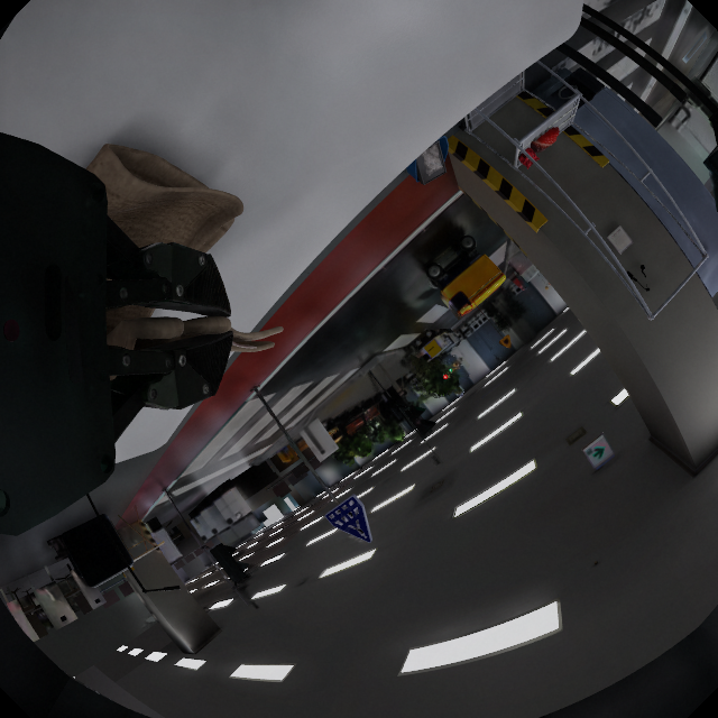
> Who's farther from the camera here, the spot at pixel column 333, row 175 or the rack seen at column 532, row 136?
rack seen at column 532, row 136
> Who's farther from the camera here, the spot at pixel column 569, row 237 or the spot at pixel column 215, row 377?
spot at pixel column 569, row 237
> Who's farther from the camera here, the spot at pixel column 451, row 94 or the spot at pixel column 266, row 294?
spot at pixel column 266, row 294
> Who's farther from the camera here, the spot at pixel column 184, row 44 or the spot at pixel column 324, row 206?
spot at pixel column 324, row 206
> What's the 3D distance the spot at pixel column 266, row 294 to the rack seen at column 532, row 136 in cm? No need to be exact. Digits only.
166
> Measure how far the spot at pixel column 569, row 237 and the spot at pixel column 333, row 175 are from each other. Use cm. No need to be exact. Digits only.
177
